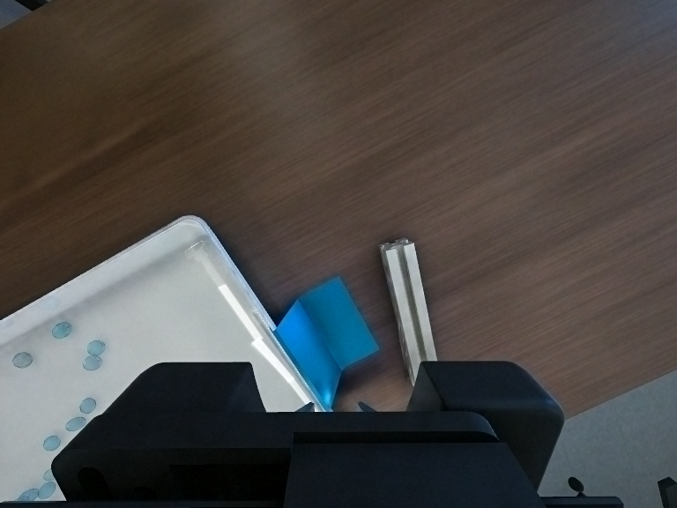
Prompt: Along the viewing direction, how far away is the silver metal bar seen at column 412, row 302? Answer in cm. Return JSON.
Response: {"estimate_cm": 18.0}

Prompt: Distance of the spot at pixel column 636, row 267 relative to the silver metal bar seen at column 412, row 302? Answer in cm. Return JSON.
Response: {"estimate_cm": 19.4}

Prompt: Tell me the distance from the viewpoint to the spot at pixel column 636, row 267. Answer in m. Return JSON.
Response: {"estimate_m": 0.207}

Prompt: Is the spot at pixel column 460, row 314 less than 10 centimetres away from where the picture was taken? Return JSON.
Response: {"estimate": false}

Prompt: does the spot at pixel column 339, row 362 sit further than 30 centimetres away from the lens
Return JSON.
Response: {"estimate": false}

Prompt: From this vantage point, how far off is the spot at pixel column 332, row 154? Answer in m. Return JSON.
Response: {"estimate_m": 0.168}

